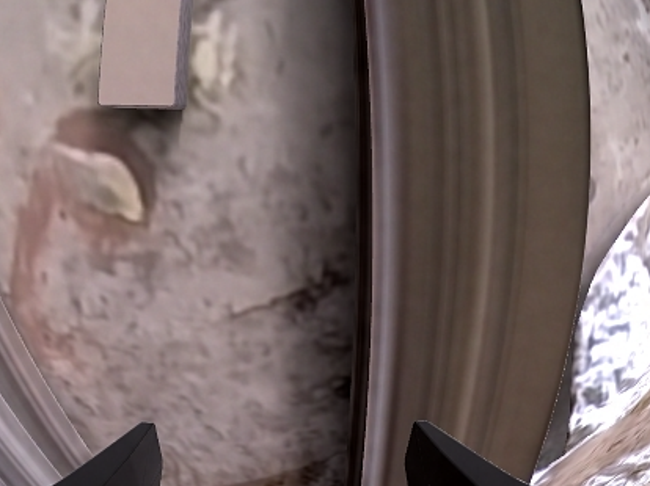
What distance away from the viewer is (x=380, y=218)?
0.137 metres

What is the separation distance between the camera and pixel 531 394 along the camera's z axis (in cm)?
15.2

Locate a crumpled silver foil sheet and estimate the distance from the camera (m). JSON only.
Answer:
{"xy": [627, 450], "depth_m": 0.235}

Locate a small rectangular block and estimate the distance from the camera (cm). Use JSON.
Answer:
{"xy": [160, 49], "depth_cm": 13.6}

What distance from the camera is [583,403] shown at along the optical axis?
0.195 m

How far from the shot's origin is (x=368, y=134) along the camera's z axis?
0.520 feet

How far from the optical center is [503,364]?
0.146 metres

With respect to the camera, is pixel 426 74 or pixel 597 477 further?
pixel 597 477

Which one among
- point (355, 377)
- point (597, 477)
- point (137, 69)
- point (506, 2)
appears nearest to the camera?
point (506, 2)

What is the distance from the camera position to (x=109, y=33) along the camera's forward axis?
0.431 feet

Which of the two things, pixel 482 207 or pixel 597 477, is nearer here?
pixel 482 207

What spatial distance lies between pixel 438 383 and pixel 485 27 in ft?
0.388

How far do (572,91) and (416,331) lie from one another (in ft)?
0.311

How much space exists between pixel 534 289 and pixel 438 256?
1.49 inches

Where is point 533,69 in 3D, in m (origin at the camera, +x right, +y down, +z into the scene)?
(0.067, -0.052, 0.121)

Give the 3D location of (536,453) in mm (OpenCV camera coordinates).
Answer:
(91, 92, 162)

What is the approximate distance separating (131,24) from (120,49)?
0.40 inches

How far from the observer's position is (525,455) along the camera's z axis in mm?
161

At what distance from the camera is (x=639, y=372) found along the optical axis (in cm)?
19.7
